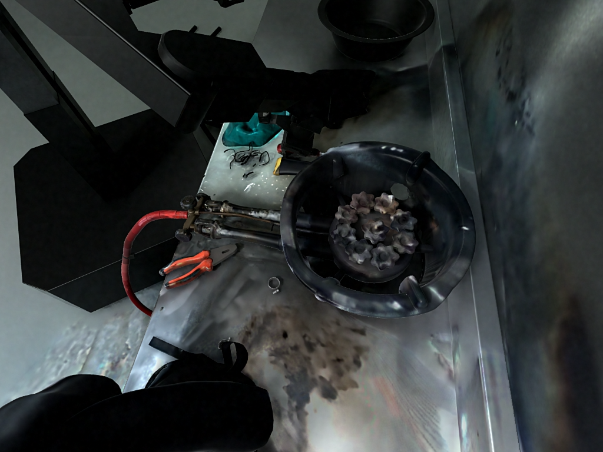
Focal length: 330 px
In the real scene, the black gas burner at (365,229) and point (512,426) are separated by 0.356 m, point to point.
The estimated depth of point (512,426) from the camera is 0.448 m.
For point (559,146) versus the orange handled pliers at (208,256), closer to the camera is point (559,146).
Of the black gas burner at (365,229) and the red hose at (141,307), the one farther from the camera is the red hose.
